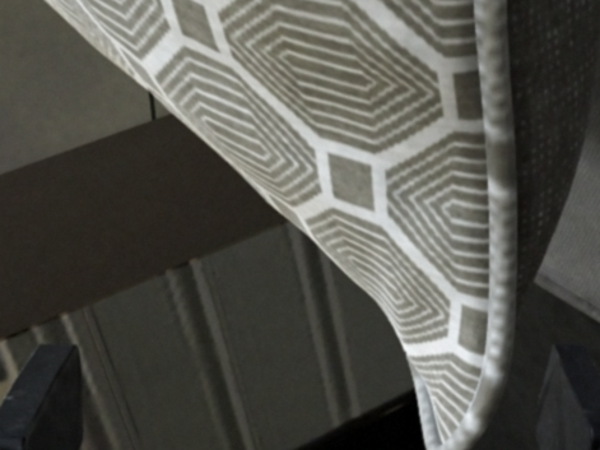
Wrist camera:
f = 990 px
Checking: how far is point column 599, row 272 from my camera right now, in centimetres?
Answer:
35cm
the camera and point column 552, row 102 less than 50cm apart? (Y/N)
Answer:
Y
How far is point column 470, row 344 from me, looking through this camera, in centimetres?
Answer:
23cm
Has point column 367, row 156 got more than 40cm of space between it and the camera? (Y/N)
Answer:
N
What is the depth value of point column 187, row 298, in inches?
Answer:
50in
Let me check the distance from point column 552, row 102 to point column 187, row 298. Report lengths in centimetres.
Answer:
108cm
